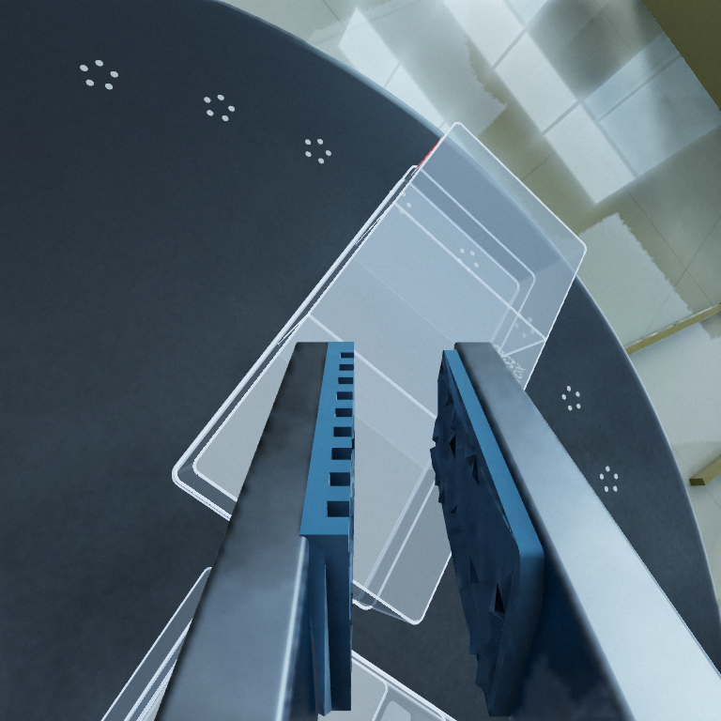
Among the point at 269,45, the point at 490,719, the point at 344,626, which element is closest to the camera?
the point at 344,626

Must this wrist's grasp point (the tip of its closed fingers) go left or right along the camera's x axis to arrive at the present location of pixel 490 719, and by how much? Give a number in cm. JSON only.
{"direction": "right", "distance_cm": 5.5}

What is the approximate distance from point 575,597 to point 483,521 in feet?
0.048

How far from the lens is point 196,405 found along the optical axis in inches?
8.23

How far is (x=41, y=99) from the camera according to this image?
0.214 metres

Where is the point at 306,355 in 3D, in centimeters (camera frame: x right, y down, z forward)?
(-0.8, -0.1, 7.2)

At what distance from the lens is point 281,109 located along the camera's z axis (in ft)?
0.874

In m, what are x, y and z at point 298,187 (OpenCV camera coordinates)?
(-0.033, -0.091, 0.258)

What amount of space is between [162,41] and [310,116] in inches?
3.15

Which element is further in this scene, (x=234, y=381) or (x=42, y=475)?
(x=234, y=381)

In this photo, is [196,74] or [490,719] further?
[196,74]

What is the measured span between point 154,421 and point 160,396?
10mm

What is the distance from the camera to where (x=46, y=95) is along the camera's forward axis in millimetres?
215

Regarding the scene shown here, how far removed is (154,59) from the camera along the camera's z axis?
242 mm

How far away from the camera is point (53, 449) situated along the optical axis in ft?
0.602

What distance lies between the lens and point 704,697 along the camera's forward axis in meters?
0.029

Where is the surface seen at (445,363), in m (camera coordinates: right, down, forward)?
(0.013, 0.000, 0.073)

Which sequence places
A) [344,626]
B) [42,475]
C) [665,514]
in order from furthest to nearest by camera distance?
[665,514] > [42,475] > [344,626]

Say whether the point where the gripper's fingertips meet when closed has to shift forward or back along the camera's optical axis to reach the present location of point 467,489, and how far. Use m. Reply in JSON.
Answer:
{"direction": "back", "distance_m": 0.025}

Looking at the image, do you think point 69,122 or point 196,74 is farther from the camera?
point 196,74

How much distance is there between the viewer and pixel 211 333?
22.0 centimetres

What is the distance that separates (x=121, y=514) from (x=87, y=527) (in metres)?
0.012

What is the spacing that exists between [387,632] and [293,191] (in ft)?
0.717

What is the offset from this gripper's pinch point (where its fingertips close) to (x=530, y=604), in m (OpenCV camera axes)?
(0.009, 0.012, -0.041)

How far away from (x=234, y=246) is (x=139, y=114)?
7.6 centimetres

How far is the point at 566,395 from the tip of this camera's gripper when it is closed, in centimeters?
25.3

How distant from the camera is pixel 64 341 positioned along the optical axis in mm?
194
